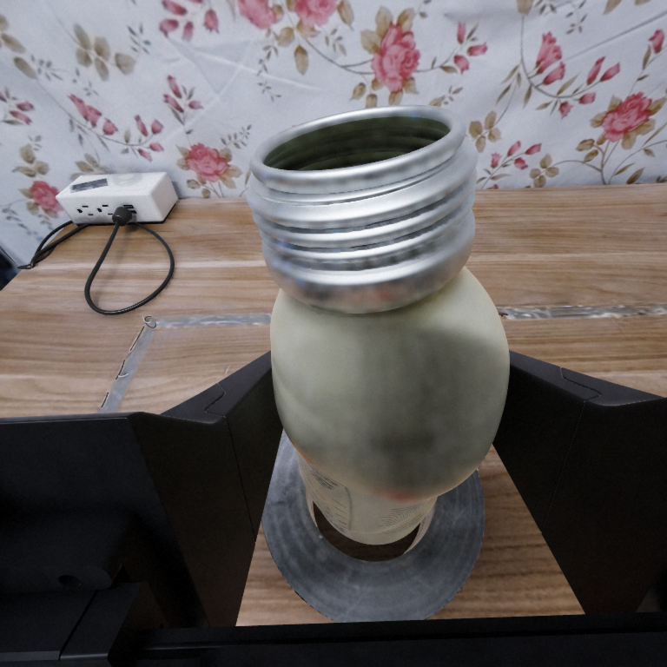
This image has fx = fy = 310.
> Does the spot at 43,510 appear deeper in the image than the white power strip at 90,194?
No.
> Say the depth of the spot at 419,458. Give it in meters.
Roughly 0.064 meters.
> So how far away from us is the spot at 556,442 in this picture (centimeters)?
Roughly 6.7 centimeters.
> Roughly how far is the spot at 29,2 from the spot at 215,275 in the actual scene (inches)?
Roughly 13.7 inches.
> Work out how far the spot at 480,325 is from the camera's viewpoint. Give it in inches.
Roughly 2.5 inches.
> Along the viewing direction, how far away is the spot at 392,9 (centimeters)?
Roughly 35.0 centimeters.
